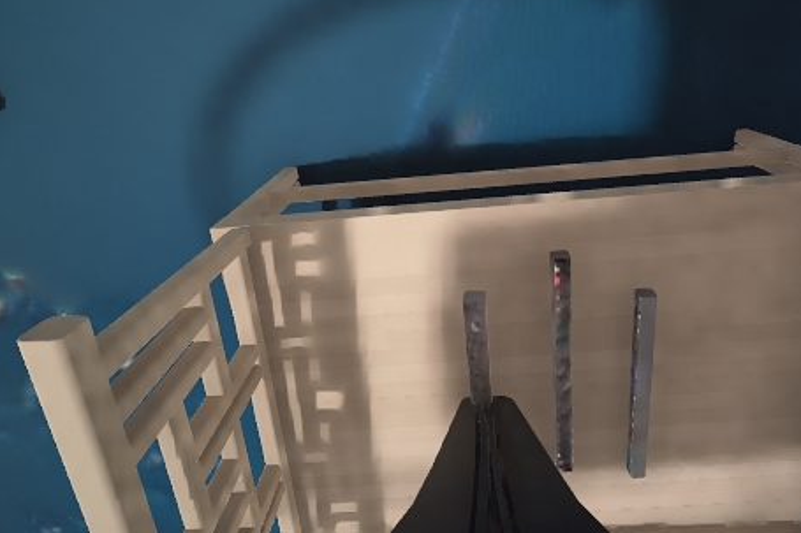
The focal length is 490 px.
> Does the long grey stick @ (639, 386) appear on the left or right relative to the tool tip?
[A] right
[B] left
A
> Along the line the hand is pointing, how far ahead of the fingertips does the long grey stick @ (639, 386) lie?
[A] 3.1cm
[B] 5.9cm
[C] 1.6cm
C
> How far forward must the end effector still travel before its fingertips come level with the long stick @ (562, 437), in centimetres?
1.6cm
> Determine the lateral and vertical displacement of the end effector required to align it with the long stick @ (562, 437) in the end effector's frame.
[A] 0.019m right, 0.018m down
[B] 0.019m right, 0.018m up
A
